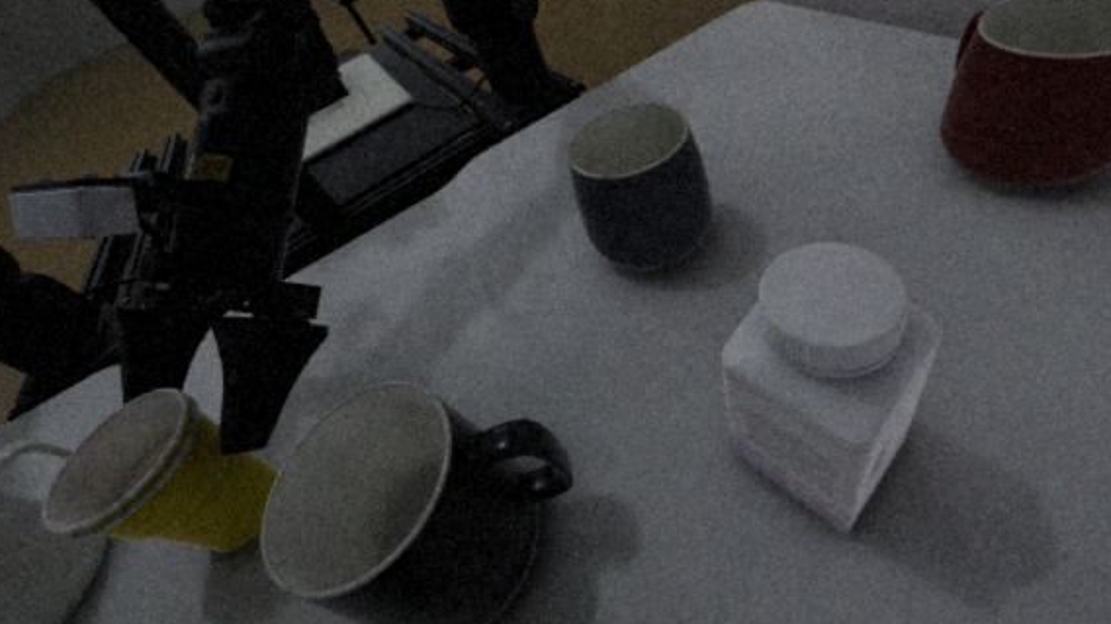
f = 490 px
- physical length of the black mug @ [372, 542]: 5 in
- the black mug @ [372, 542] range from camera: 10 in
- true width of the dark grey mug @ [650, 155]: 3 in
- the dark grey mug @ [650, 155] vs the red cup @ [1092, 75] nearer: The red cup
